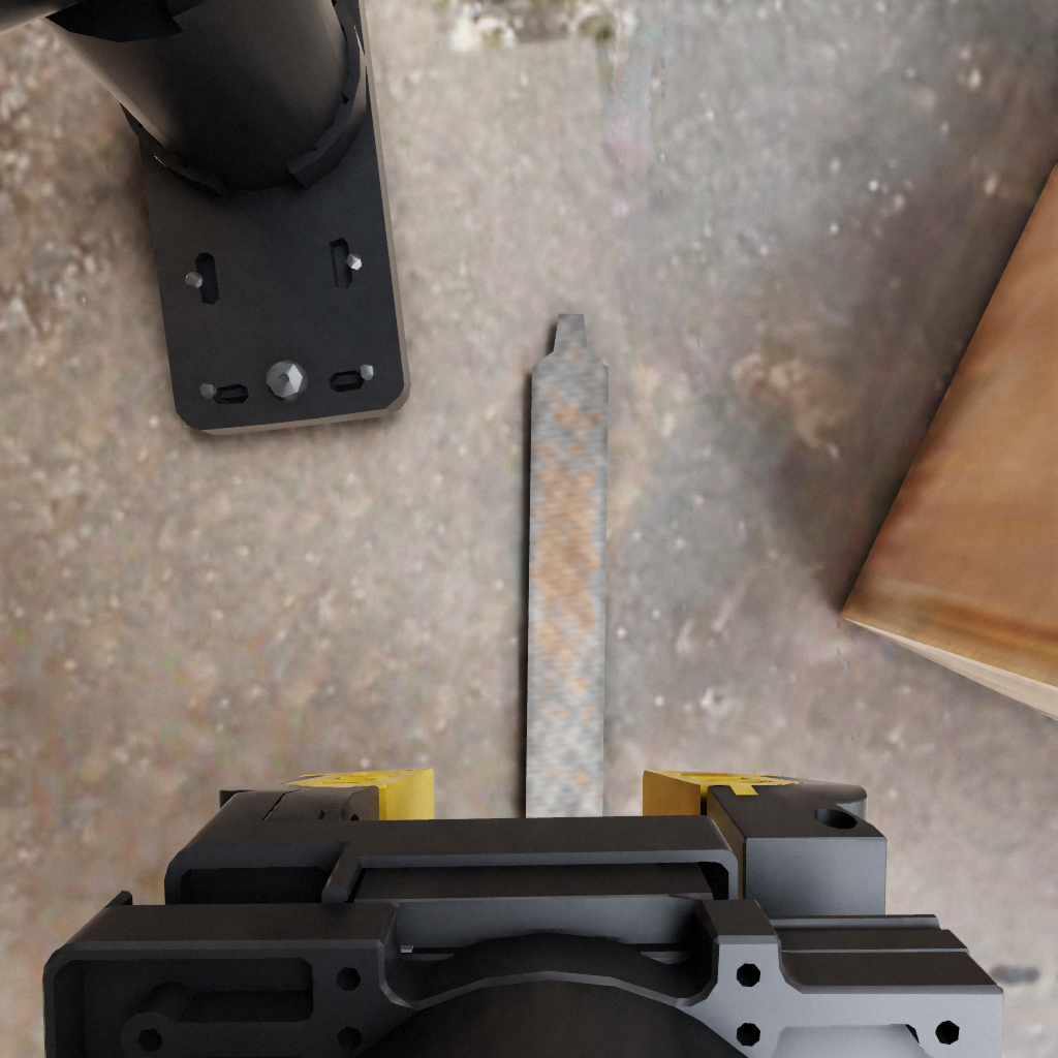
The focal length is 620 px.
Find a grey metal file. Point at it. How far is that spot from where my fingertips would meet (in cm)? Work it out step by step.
Where the fingertips would meet: pixel (538, 800), depth ≈ 16.1 cm
Grey metal file: pixel (551, 771), depth ≈ 20.1 cm
Forward = object depth − fingertip depth = 20.1 − 16.1 = 4.0 cm
Right of the fingertips ≈ 0.5 cm
Down from the fingertips ≈ 0.8 cm
Straight-line distance = √(forward² + right² + down²) = √(4.0² + 0.5² + 0.8²) = 4.1 cm
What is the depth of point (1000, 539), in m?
0.152
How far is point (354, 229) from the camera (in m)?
0.184
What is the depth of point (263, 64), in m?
0.143
